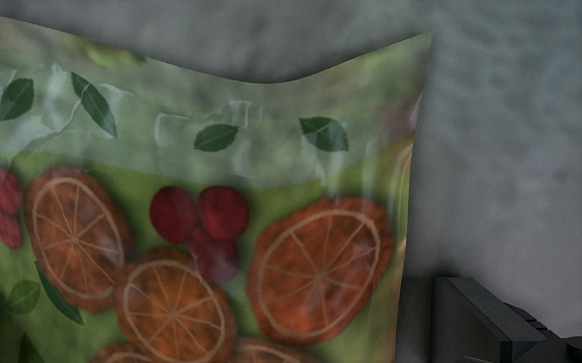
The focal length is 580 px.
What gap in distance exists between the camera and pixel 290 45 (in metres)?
0.110

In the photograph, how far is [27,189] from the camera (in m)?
0.103

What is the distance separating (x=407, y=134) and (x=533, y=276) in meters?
0.041

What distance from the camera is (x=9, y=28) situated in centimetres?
10.3

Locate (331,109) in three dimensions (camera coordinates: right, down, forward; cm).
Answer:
(0.7, -1.2, 9.8)

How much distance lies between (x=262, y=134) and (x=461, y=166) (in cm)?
3.9

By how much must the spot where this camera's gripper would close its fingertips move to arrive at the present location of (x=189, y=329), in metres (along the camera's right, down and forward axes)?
(-0.002, -0.004, -0.024)

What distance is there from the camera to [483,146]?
11.1 cm

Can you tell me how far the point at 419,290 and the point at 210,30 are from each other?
0.064 metres

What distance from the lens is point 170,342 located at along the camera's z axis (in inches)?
3.76

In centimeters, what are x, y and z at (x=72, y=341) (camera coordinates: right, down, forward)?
(-3.8, 2.8, 10.0)

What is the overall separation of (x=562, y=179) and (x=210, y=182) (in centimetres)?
6.6

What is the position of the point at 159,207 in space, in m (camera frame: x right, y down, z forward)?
(-0.022, 0.004, 0.099)

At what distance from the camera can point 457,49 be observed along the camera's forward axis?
0.109 meters

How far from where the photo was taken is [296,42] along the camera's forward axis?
110 millimetres

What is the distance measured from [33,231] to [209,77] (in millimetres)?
41

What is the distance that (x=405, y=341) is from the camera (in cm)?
11.5

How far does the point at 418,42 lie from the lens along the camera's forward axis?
9.5 centimetres

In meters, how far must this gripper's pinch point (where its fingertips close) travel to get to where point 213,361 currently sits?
0.024

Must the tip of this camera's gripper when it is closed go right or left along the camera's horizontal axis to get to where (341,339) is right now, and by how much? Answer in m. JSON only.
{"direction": "right", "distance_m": 0.024}
